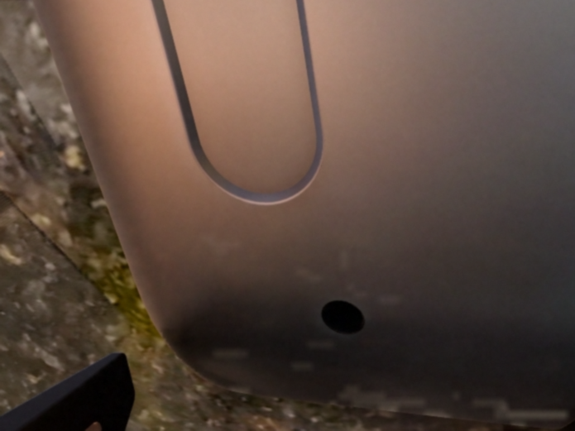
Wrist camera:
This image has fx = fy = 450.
The in-plane displacement between the gripper axis and the spot at pixel (40, 120) amounts to 94 mm left and 47 mm up.
The forward distance from the fingertips along the gripper's axis to the spot at pixel (14, 364) is 67 mm.
Distance from the fingertips to the spot at pixel (11, 102): 128 mm.
To center on the spot at pixel (14, 364), the arm must translate left.
